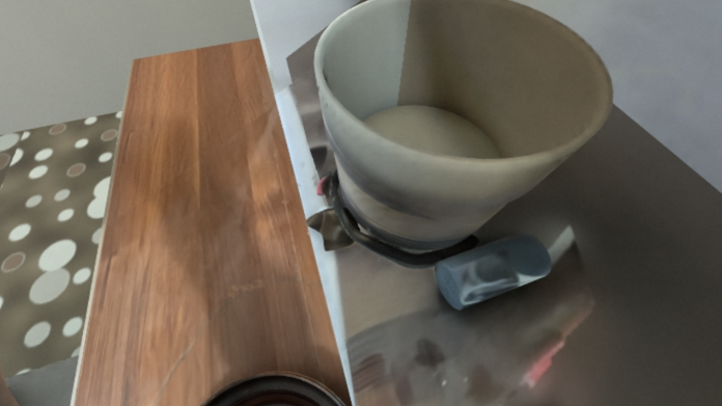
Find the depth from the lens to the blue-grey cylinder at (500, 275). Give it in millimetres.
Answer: 169 millimetres
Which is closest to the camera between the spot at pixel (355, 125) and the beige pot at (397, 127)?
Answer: the spot at pixel (355, 125)
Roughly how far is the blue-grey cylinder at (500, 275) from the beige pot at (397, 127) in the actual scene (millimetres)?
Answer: 151 millimetres
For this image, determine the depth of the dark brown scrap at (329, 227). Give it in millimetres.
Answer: 210 millimetres
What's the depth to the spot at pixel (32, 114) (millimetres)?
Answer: 1233 millimetres
